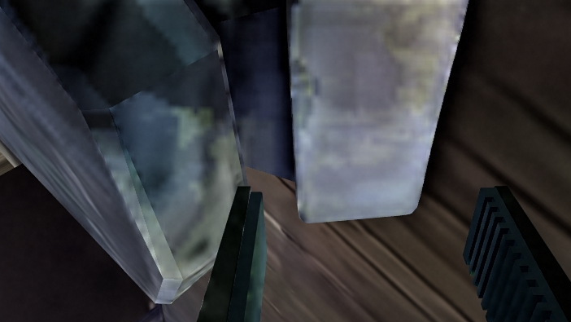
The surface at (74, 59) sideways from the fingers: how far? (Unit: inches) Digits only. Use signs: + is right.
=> -3
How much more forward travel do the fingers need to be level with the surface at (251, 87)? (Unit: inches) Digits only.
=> 2
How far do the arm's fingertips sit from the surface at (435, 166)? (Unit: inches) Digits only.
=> 3
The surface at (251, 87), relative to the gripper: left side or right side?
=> left
